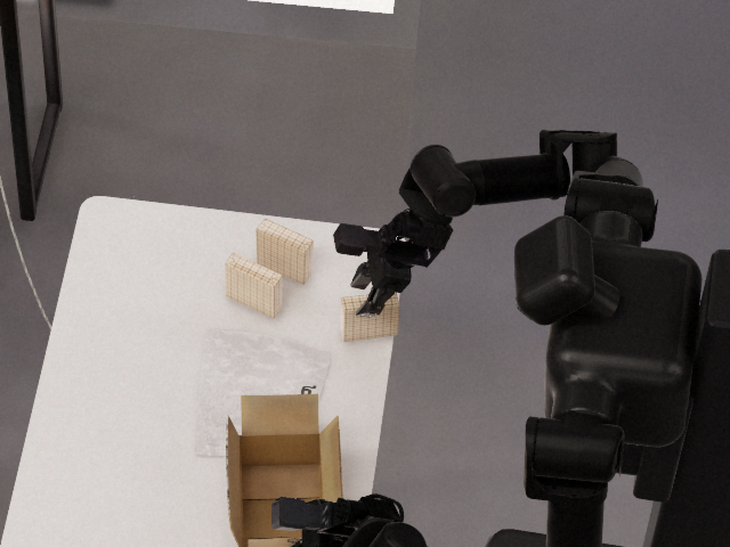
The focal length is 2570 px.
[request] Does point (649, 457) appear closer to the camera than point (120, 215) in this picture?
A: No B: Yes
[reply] B
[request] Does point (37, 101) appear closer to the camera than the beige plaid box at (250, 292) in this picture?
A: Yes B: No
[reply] B
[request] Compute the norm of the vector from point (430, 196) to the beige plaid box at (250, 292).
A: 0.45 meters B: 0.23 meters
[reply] A
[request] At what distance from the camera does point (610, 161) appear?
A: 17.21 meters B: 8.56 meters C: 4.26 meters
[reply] C
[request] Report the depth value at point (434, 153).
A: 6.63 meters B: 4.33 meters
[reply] B
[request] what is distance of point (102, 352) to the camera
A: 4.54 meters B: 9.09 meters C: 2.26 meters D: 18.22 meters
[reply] A
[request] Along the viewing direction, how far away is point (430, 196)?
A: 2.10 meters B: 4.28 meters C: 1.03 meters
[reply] B
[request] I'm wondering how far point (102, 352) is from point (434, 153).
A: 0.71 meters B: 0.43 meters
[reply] A
